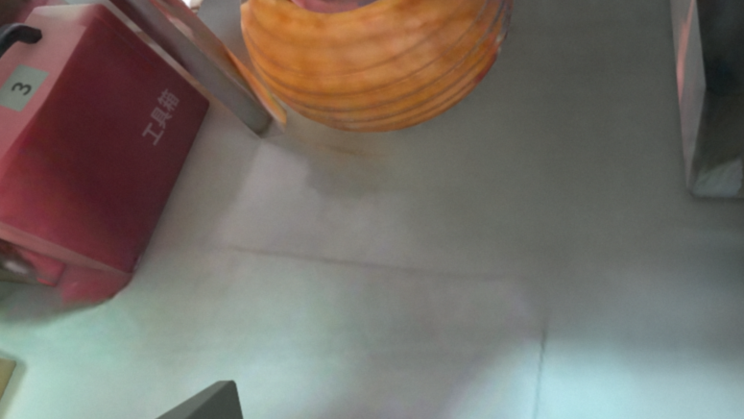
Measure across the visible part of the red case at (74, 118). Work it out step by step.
Real span ≈ 26.4 cm
Endpoints: (19, 244), (119, 18)
Span in pixels = √((119 - 19)² + (244 - 18)²) = 247 px
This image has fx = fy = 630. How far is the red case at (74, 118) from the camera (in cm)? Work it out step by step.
Depth = focal length × real span / span in pixels = 630 × 26.4 / 247 = 67.3 cm
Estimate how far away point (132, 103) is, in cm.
73.9
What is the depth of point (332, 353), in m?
0.670
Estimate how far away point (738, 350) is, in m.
0.583
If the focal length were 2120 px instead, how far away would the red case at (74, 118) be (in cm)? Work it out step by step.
Depth = focal length × real span / span in pixels = 2120 × 26.4 / 247 = 226.6 cm
